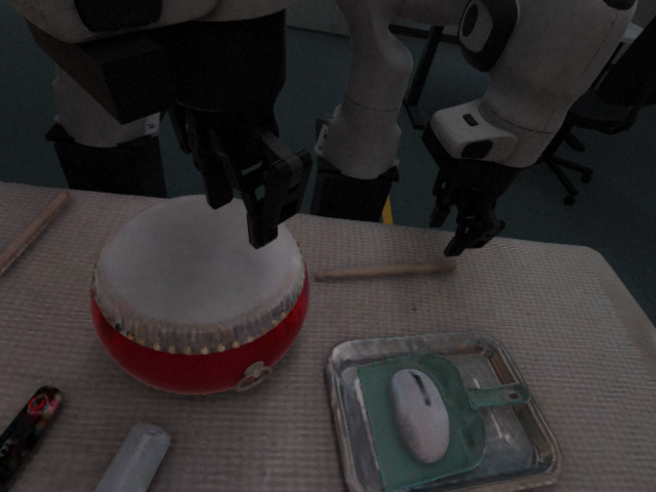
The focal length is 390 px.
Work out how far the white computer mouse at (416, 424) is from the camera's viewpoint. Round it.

42 cm

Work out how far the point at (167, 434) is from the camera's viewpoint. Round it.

38 cm

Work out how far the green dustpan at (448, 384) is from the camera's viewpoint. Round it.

49 cm

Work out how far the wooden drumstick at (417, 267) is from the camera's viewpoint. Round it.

62 cm

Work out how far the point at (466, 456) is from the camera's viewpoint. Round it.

44 cm

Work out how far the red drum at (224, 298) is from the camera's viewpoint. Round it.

38 cm

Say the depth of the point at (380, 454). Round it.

42 cm

